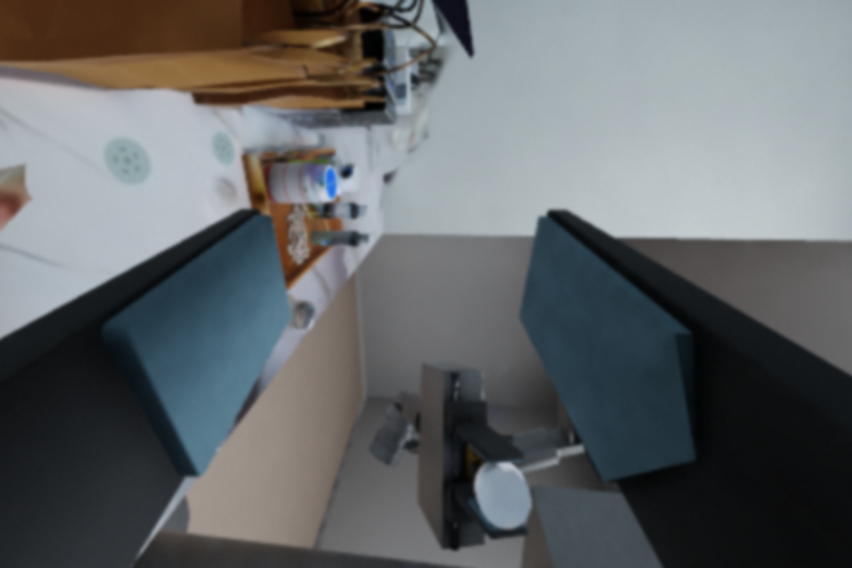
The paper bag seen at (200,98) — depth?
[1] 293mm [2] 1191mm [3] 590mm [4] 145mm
1
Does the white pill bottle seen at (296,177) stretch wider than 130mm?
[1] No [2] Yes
1
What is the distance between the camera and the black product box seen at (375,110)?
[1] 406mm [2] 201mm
1
